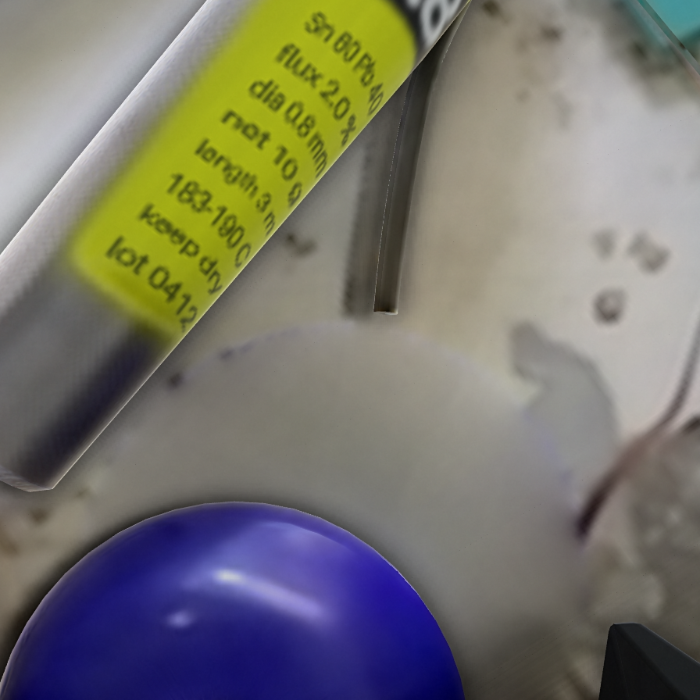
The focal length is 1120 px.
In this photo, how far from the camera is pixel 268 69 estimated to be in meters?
0.102

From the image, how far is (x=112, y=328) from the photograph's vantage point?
105 millimetres

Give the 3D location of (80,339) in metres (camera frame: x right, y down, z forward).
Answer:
(-0.025, -0.001, 0.104)

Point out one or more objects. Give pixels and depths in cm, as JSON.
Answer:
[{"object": "grey-brown thin stick", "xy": [391, 240], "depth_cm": 11.8}, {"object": "solder tube", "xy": [297, 33], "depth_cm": 10.2}]

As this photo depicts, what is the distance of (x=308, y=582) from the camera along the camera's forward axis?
0.111m

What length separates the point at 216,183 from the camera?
0.340ft

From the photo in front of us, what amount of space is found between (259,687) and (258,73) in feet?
0.188

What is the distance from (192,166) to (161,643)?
1.77 inches

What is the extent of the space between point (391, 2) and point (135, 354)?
4.0cm

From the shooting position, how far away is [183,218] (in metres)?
0.104

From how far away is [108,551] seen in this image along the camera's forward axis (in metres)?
0.112

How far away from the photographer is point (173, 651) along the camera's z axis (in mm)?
106

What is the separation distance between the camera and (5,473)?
0.107 metres

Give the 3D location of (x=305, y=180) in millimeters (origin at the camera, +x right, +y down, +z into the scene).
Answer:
(-4, -16, 109)

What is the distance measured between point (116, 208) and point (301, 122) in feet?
0.062
